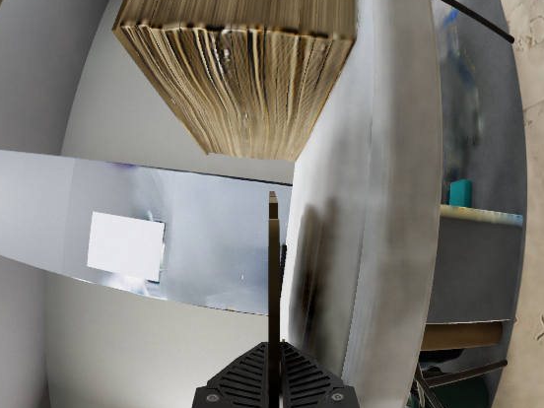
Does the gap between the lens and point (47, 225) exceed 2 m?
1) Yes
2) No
2
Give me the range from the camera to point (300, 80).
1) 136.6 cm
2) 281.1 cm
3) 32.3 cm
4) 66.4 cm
3
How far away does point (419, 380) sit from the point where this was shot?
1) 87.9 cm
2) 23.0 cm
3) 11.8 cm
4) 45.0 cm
4
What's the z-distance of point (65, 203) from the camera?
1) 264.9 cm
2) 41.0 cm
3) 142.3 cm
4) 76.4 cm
4
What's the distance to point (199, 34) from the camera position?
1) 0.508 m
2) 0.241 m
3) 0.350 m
2
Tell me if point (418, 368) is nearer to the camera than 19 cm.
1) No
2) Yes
1
